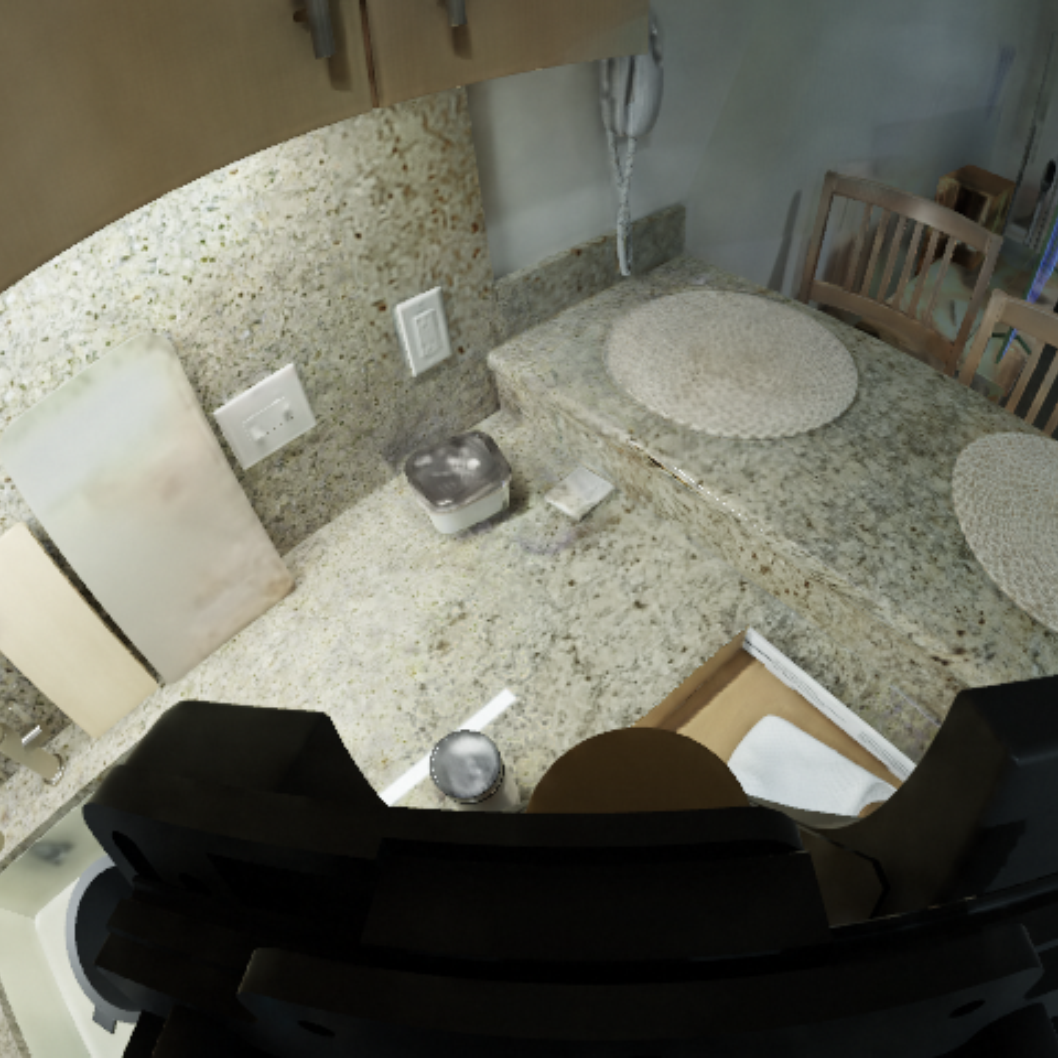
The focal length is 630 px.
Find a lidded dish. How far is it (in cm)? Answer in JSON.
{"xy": [448, 481], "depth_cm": 83.2}
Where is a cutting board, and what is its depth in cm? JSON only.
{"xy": [164, 567], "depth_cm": 63.2}
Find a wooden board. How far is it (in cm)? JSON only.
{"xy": [45, 622], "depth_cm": 53.4}
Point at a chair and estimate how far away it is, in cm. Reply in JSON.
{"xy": [915, 327], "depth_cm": 140.2}
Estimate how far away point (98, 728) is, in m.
0.627
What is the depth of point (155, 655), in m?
0.659
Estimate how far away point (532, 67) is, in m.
0.384
